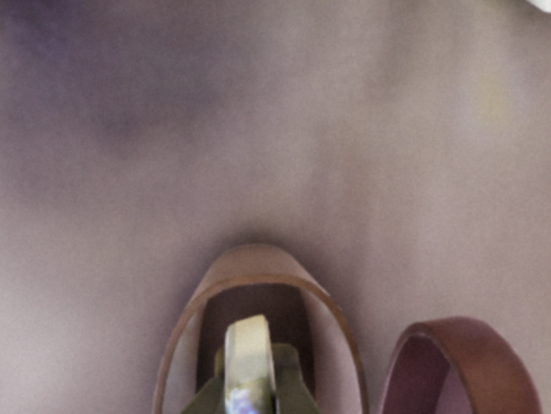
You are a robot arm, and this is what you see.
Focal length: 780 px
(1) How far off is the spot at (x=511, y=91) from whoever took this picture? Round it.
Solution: 17 cm or so.
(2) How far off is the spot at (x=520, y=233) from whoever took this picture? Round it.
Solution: 18 cm or so.
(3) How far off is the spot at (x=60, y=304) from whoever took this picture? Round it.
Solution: 18 cm or so.
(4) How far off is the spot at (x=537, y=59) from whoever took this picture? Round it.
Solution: 16 cm or so.
